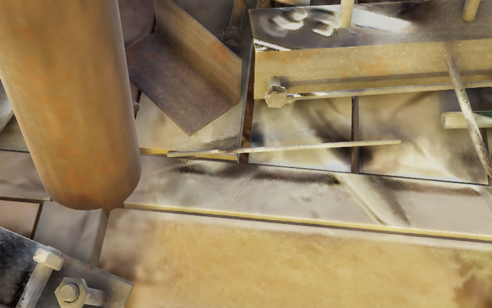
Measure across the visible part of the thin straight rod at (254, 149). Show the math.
Physical size ~ 14.0 cm
Endpoints: (167, 154), (401, 141)
Apparent size = sqrt((401 - 167)**2 + (154 - 141)**2) = 234 px
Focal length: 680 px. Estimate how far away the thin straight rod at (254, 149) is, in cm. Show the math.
Depth = focal length * physical size / apparent size = 680 * 14.0 / 234 = 40.7 cm
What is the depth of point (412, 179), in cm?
40.0
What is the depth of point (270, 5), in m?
0.45
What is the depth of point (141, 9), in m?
0.47
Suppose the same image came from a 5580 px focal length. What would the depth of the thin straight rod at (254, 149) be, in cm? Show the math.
Depth = focal length * physical size / apparent size = 5580 * 14.0 / 234 = 333.8 cm
